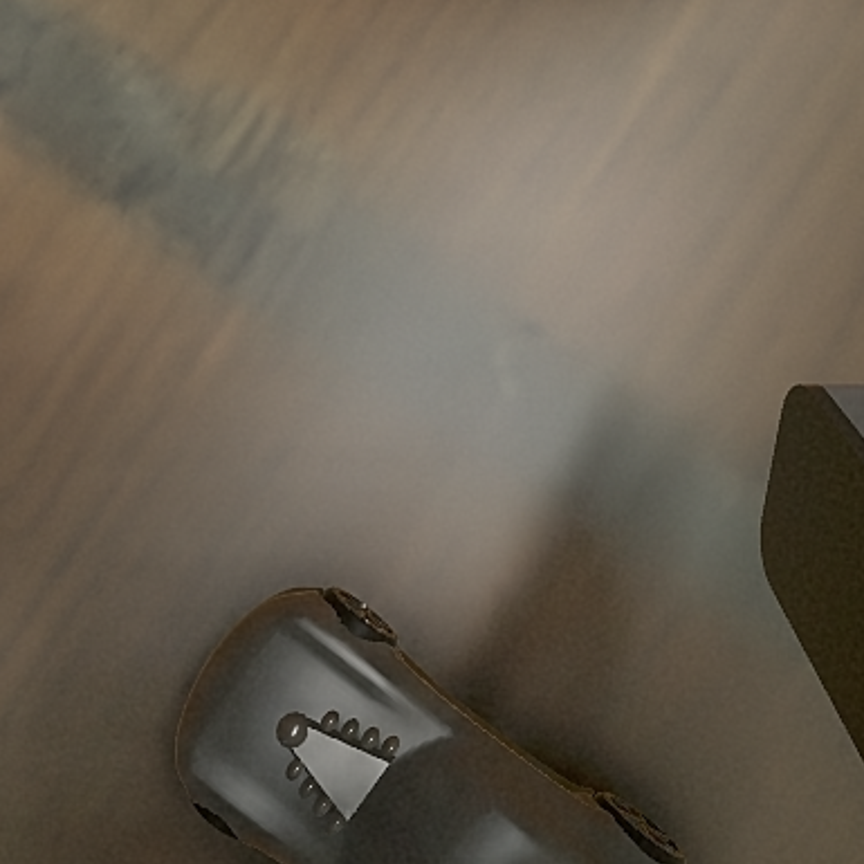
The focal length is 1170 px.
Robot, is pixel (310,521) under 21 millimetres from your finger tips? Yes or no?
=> No.
